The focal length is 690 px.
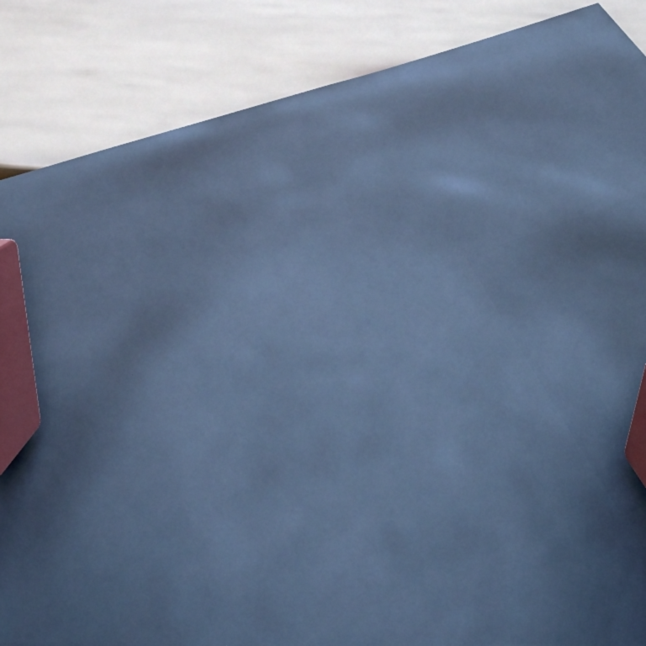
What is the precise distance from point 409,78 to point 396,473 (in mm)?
67

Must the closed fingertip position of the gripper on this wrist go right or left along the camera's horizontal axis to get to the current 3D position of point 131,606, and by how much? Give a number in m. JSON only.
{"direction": "left", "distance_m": 0.022}

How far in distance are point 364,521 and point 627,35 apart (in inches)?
3.89

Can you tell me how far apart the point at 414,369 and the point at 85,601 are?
0.047 m

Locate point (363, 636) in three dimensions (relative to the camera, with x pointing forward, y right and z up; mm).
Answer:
(73, 4, -33)

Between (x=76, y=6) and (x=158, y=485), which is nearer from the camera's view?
(x=158, y=485)

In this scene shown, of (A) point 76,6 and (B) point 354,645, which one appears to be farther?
(A) point 76,6

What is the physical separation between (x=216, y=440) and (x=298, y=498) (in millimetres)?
12

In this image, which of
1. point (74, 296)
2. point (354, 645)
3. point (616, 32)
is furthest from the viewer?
point (616, 32)

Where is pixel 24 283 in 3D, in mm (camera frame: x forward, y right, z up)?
(95, -41, 6)

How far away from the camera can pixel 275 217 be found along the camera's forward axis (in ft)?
0.330

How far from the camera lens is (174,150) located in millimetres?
106

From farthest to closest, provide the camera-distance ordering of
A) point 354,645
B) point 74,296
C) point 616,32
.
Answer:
point 616,32 > point 74,296 > point 354,645

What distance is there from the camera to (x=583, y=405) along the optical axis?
0.285ft

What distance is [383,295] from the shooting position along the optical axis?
0.310 feet

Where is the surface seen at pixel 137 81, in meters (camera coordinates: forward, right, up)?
(0.117, -0.031, 0.041)

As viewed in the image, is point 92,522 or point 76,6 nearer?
point 92,522

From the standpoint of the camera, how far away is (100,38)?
122mm

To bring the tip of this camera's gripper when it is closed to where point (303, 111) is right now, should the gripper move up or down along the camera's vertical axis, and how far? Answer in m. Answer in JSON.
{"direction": "up", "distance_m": 0.037}

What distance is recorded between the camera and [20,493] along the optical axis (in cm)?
8.1

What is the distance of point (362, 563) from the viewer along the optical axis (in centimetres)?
7.7

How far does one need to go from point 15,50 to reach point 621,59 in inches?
4.08

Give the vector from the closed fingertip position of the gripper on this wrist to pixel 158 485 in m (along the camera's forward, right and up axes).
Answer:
(0.003, -0.021, -0.016)

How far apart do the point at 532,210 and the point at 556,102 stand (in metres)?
0.023

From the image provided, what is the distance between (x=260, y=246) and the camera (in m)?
0.098

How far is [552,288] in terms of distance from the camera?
0.310 ft

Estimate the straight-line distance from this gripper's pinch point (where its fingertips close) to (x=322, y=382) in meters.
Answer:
0.011
